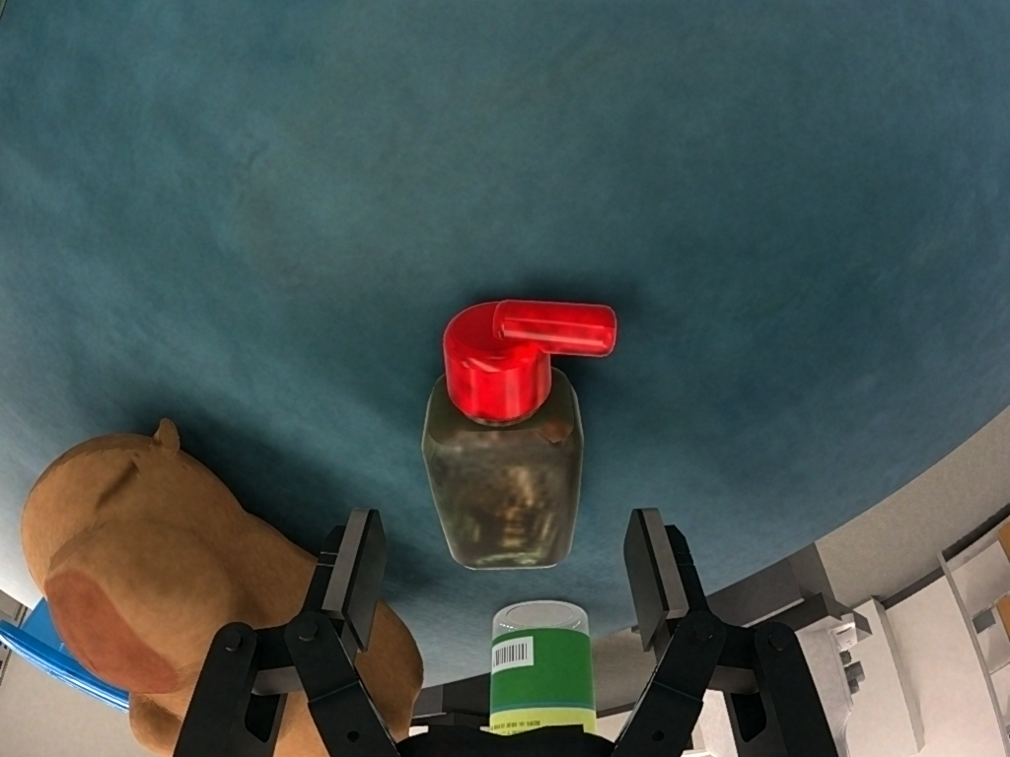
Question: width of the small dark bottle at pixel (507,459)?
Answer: 4.4 centimeters

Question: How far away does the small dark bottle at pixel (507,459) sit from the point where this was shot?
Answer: 12.7 centimeters

